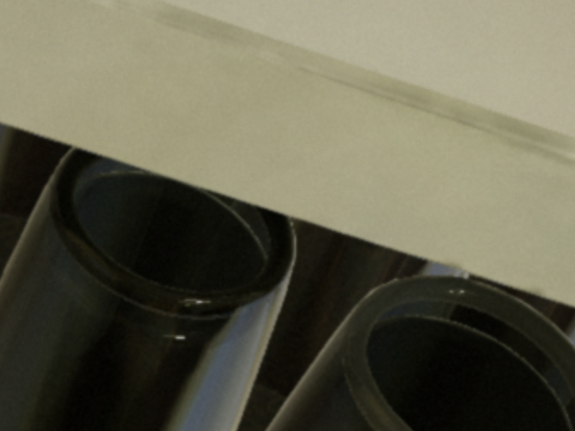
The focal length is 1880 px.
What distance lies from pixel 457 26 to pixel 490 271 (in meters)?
0.030

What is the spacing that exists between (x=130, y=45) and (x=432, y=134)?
3.6 cm

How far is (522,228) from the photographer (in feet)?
0.746

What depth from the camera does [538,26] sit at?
0.238m

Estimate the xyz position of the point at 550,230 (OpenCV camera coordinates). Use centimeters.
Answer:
(3.2, 0.2, 22.7)

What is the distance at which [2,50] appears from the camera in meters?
0.216

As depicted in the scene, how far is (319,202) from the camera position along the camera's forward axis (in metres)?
0.227

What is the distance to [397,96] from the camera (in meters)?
0.217

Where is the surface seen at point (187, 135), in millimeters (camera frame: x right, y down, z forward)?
(-12, -9, 222)

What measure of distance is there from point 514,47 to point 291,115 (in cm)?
3.2

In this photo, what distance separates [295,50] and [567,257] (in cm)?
4.3

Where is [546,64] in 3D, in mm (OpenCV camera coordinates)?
(32, -19, 232)

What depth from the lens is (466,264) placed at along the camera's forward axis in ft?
0.761

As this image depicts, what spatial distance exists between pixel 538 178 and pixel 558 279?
16 millimetres

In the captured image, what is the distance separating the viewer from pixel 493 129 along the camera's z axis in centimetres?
21.8

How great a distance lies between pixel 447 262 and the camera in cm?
23.2

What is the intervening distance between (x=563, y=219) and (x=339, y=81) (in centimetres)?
3.3

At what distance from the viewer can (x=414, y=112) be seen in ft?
0.713
